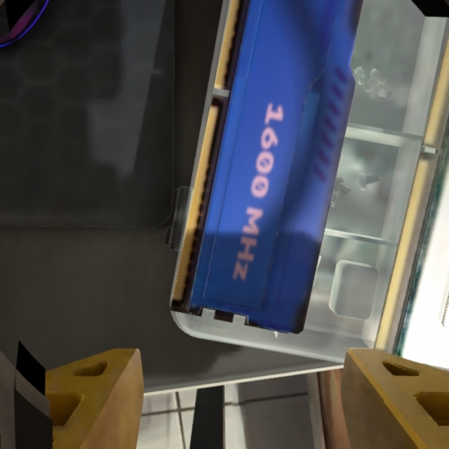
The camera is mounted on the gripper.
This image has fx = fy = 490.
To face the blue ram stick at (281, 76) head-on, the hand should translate 1 centimetre to the right and 5 centimetres up.
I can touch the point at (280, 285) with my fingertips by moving 1 centimetre to the right, 1 centimetre up and 2 centimetres forward.
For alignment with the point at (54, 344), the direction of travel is left.
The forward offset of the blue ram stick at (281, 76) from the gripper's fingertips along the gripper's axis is 4 centimetres.
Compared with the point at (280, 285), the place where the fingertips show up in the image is lower.
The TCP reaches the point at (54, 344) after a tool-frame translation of 7 centimetres to the left, 5 centimetres down and 6 centimetres forward.
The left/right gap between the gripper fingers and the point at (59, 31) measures 6 centimetres to the left.
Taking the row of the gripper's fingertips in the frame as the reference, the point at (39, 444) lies below it.
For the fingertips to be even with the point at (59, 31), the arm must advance 10 centimetres.
